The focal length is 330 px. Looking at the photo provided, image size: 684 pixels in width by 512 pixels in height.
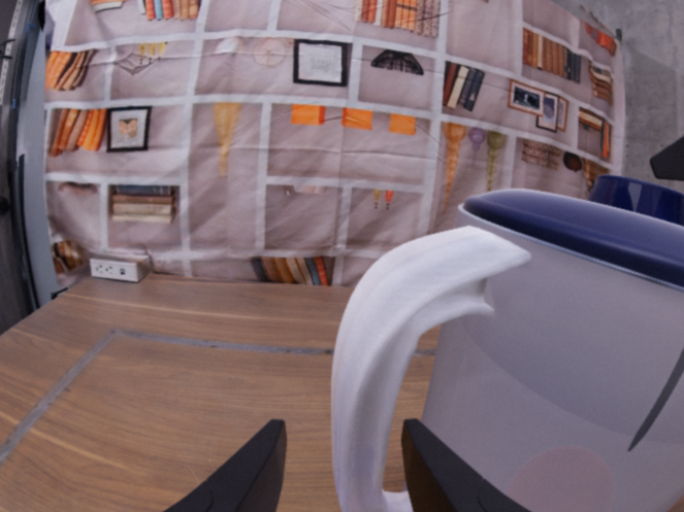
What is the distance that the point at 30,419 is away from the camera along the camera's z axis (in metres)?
0.218

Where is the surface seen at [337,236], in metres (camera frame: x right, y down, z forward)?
(-0.009, -0.042, 0.693)

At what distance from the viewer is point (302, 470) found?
0.868 ft

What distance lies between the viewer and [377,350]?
7.0 centimetres

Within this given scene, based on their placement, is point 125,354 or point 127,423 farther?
point 125,354

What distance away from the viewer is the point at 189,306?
0.563m

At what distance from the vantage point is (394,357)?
0.087 meters

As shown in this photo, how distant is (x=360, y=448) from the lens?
0.323ft

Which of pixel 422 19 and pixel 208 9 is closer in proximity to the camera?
pixel 208 9

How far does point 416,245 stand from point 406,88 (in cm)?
63.8

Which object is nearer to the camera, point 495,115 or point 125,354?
point 125,354

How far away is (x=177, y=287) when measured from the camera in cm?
63.5

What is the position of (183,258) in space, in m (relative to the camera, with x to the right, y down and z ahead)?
(-0.357, 0.005, 0.674)

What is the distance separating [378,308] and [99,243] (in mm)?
818

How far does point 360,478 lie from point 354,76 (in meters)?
0.657

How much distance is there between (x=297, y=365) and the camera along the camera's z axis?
0.436 meters

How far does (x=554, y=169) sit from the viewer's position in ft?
2.338

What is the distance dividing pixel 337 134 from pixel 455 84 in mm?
291

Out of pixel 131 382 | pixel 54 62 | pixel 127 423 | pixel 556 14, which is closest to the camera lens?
pixel 127 423

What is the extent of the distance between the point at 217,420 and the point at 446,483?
12.95 inches

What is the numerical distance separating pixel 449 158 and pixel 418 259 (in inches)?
25.97

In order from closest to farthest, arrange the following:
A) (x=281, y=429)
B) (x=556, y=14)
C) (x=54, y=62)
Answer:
1. (x=281, y=429)
2. (x=54, y=62)
3. (x=556, y=14)

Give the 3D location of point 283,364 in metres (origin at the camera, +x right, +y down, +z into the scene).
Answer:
(-0.082, 0.152, 0.435)
